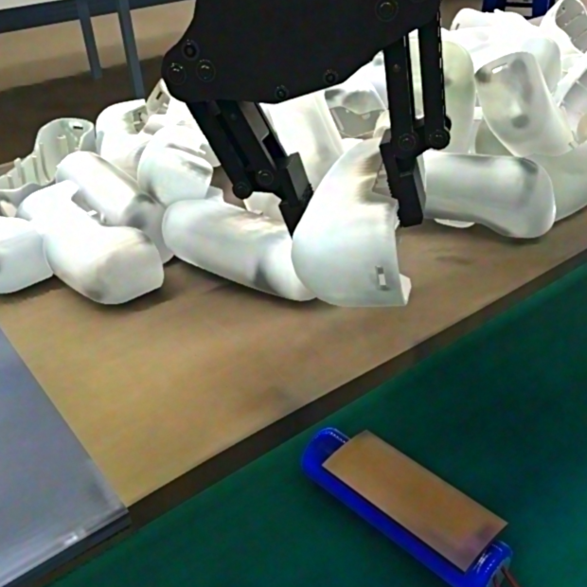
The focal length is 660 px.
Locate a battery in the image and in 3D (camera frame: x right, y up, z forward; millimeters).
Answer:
[450,522], at (43, -63, 182)

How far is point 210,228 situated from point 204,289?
2.9 cm

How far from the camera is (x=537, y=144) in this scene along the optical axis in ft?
1.06

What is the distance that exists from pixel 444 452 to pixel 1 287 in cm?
20.9

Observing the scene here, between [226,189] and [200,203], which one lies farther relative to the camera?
[226,189]

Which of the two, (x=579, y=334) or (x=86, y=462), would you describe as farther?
(x=579, y=334)

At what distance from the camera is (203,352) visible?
10.58 inches

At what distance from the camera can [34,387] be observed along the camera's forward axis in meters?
0.26

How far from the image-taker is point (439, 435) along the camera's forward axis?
0.773 ft

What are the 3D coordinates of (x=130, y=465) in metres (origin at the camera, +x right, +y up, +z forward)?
(-0.055, -0.058, 0.221)

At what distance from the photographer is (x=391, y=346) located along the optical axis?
26.6cm

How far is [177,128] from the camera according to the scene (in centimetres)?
37.5

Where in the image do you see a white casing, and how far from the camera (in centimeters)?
(346, 223), 18.8 centimeters

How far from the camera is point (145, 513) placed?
0.701 feet

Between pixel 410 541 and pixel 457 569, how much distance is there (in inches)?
0.69

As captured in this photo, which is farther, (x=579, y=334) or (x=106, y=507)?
(x=579, y=334)

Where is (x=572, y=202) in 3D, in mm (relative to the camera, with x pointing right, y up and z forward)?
(139, 46, 328)

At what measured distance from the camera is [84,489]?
0.21 m

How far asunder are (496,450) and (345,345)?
72mm
